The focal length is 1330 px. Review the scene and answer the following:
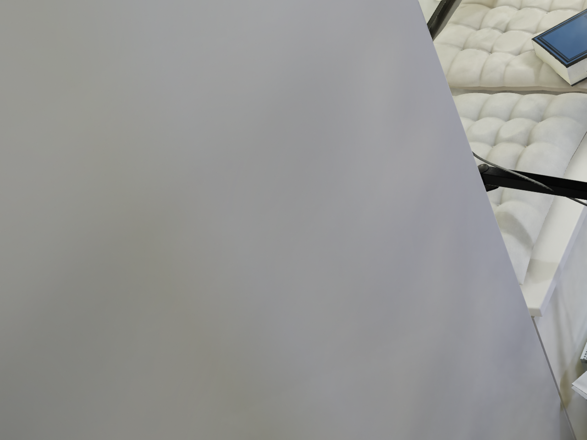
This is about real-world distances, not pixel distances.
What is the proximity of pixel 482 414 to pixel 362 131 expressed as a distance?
0.559 metres

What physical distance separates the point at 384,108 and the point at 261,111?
0.276 m

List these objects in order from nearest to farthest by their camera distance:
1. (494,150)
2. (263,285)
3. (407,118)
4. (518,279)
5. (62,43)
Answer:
(62,43), (263,285), (407,118), (518,279), (494,150)

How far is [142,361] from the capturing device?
4.306 ft

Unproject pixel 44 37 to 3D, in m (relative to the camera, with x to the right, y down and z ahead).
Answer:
(-0.221, -0.161, 1.177)

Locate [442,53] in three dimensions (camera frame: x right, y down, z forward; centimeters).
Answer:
(29.5, -33.0, 263.0)

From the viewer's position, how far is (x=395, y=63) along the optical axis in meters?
1.715

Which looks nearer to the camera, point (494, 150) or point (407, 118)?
point (407, 118)

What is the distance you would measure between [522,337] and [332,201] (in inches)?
24.71

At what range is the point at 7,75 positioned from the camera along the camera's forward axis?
1.142 metres

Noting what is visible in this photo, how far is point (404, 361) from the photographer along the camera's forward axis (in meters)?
1.772

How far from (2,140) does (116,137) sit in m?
0.149

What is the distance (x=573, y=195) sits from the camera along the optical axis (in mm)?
2086

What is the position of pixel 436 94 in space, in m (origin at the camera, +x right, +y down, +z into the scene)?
(0.196, -0.172, 1.816)

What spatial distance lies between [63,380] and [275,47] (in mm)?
471

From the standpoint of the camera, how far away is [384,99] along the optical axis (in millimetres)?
1696

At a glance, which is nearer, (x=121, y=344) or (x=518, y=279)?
(x=121, y=344)

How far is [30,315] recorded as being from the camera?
117.9 centimetres

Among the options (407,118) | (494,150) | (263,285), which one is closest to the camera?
(263,285)

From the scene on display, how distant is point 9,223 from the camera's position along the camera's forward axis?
115.2cm

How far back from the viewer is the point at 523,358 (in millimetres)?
2107

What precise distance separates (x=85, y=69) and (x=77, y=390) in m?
0.297

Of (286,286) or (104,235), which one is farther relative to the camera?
(286,286)
